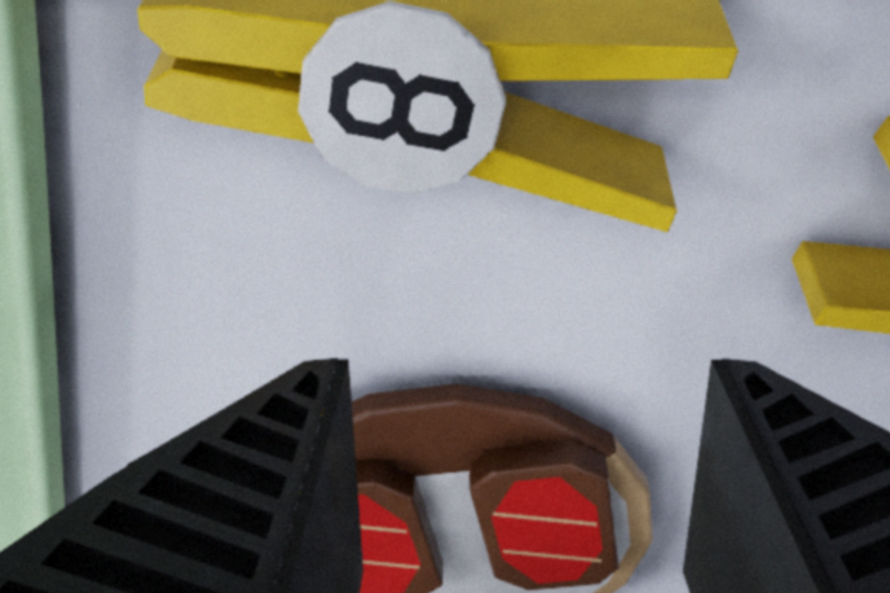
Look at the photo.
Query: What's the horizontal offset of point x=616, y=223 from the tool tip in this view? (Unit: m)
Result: Roughly 0.018 m to the right.
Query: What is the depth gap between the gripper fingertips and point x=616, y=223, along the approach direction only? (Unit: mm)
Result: Point x=616, y=223: 69 mm.
